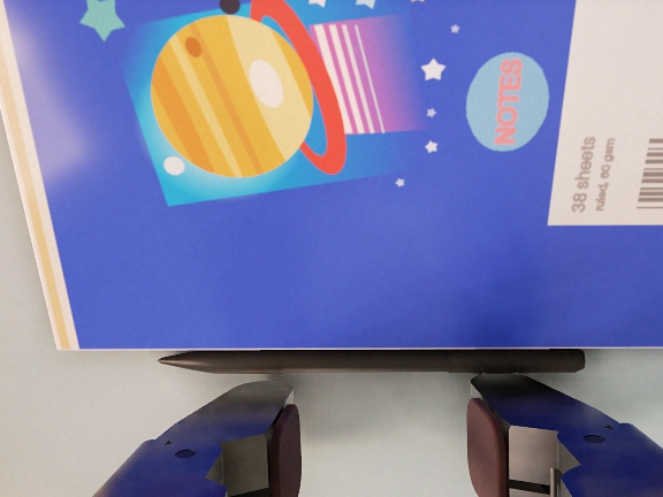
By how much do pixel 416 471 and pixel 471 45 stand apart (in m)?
0.154

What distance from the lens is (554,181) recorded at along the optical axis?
0.178m

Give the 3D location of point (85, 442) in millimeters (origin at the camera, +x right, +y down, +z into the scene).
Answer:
(-90, 71, 234)

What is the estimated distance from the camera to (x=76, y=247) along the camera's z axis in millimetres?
193

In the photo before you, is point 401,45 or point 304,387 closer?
point 401,45

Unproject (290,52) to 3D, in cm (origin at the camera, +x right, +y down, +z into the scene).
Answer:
(-1.1, -5.2, 16.7)

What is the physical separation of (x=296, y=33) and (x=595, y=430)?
0.128 meters

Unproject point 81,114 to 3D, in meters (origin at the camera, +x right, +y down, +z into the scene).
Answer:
(-0.069, -0.037, 0.176)

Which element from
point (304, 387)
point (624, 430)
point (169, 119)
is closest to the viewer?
point (624, 430)

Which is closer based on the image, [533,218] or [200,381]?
[533,218]

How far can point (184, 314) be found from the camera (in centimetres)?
20.1

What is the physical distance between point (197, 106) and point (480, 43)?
0.078m

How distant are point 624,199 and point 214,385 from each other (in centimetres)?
14.7

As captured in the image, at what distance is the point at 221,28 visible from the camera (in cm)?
16.5

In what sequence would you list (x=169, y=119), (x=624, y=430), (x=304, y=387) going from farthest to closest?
(x=304, y=387), (x=169, y=119), (x=624, y=430)

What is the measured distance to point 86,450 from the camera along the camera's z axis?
23.5cm

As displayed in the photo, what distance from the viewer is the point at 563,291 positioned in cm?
19.3

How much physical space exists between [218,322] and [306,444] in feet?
0.205

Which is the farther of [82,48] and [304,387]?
[304,387]

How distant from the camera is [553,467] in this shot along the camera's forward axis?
162 millimetres

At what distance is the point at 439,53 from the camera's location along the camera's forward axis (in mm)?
165

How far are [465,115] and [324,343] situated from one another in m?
0.084

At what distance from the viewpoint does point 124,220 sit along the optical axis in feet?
0.619
